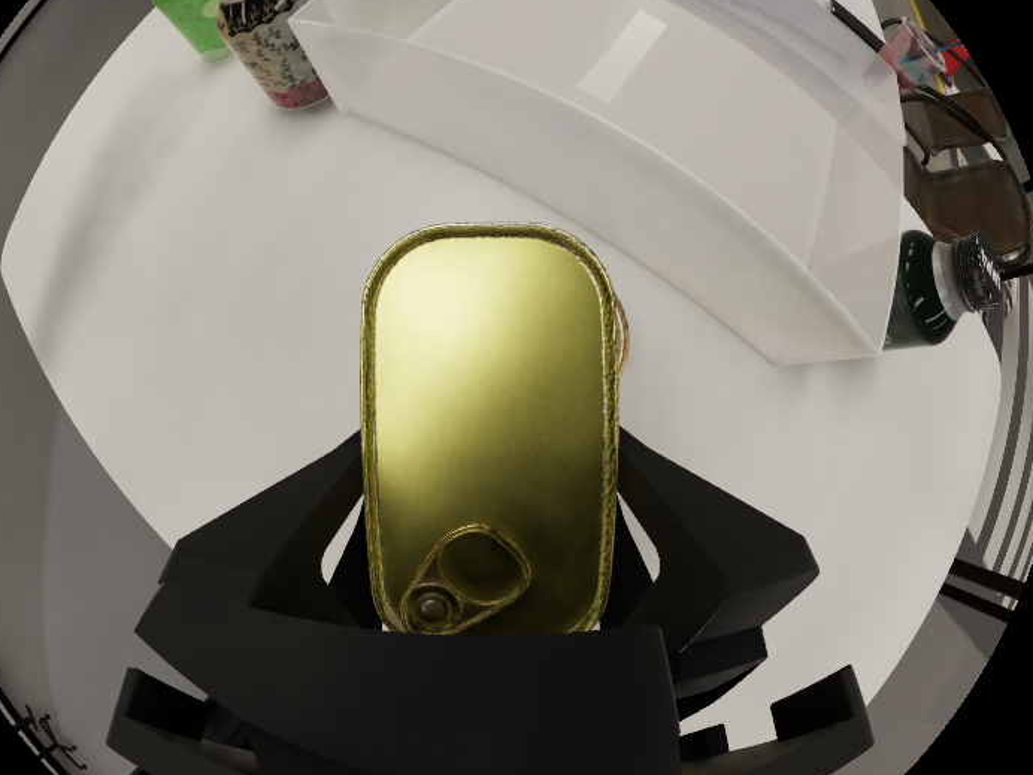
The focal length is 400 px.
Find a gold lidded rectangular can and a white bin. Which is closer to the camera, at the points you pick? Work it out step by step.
Gold lidded rectangular can: pixel (502, 518), depth: about 8.5 cm
White bin: pixel (650, 121), depth: about 21.0 cm
Compare the depths: 8.5 < 21.0
Closer: gold lidded rectangular can
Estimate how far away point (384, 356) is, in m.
0.087
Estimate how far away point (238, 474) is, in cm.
21.4
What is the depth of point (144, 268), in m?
0.224
